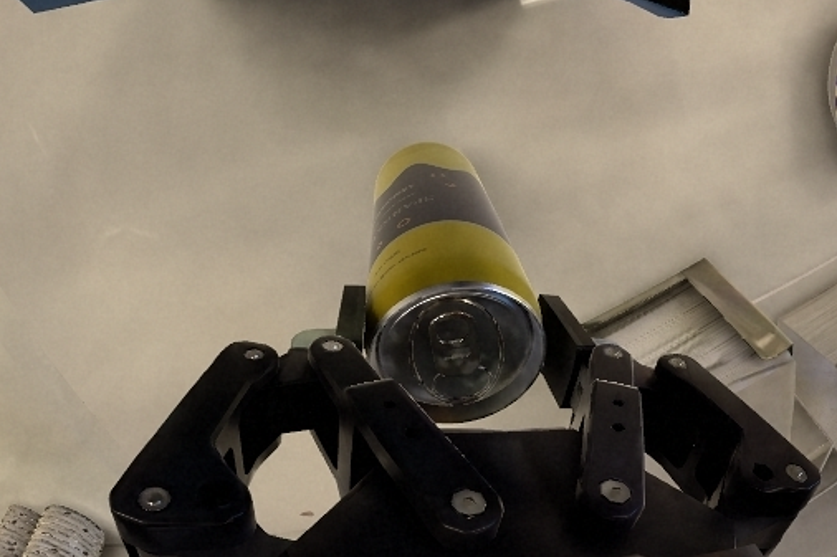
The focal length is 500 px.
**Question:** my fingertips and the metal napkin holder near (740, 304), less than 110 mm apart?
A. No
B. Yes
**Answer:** A

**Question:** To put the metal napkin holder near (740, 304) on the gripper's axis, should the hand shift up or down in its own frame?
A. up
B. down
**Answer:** B

